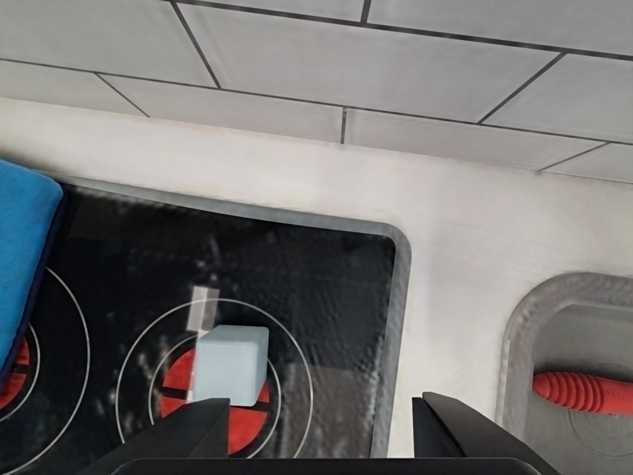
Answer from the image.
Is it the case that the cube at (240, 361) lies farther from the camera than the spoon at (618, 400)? no
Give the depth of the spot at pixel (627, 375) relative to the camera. about 195 millimeters
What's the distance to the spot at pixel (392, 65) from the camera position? about 81 millimeters
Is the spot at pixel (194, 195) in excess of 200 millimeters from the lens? no
